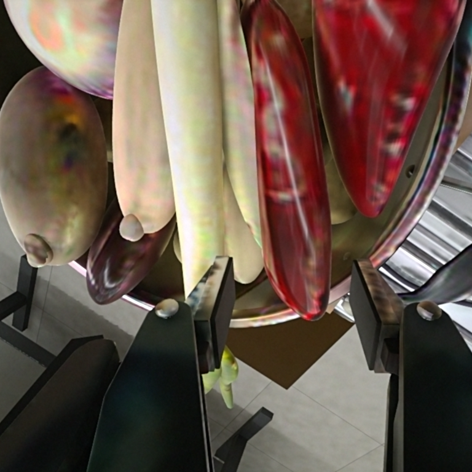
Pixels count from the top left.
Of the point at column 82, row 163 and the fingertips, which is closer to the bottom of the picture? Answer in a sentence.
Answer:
The fingertips are nearer the bottom of the picture than the point at column 82, row 163.
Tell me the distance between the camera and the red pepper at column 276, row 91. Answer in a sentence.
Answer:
The estimated depth of the red pepper at column 276, row 91 from the camera is 109 millimeters.
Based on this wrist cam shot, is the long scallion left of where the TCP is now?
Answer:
yes
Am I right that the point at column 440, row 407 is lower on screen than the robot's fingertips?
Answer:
Yes.
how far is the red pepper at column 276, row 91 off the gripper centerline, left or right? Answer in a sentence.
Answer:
For the fingers to line up with the red pepper at column 276, row 91, the hand should shift 6 millimeters left.
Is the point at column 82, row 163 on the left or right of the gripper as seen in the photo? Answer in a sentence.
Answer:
In this image, the point at column 82, row 163 sits on the gripper's left.
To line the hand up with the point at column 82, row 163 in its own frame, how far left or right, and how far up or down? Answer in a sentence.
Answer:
The sideways and vertical offset from the gripper's axis to the point at column 82, row 163 is 111 millimeters left and 29 millimeters up.
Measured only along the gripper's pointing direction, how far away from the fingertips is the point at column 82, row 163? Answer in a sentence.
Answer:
Ignoring sideways offset, the point at column 82, row 163 is ahead of the fingertips along the gripper's axis by 64 millimeters.
